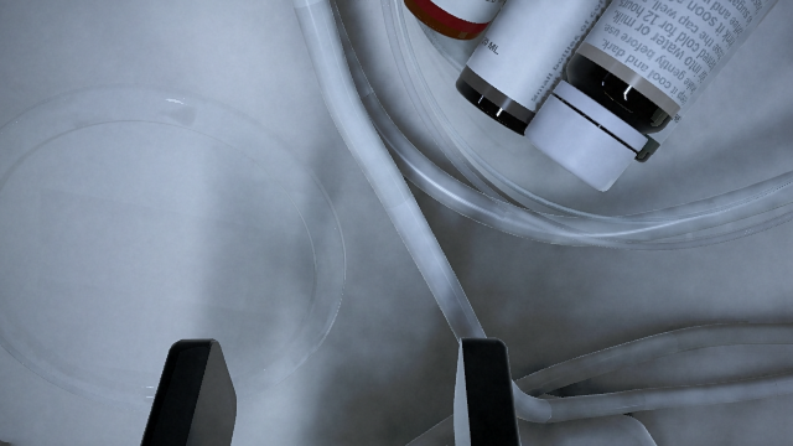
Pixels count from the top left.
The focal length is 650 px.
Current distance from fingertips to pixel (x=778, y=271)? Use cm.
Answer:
19.0 cm.
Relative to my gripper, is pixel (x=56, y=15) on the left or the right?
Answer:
Left.
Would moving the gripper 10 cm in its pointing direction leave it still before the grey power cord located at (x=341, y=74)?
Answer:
No.
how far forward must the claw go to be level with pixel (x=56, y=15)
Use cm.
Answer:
10.0 cm.
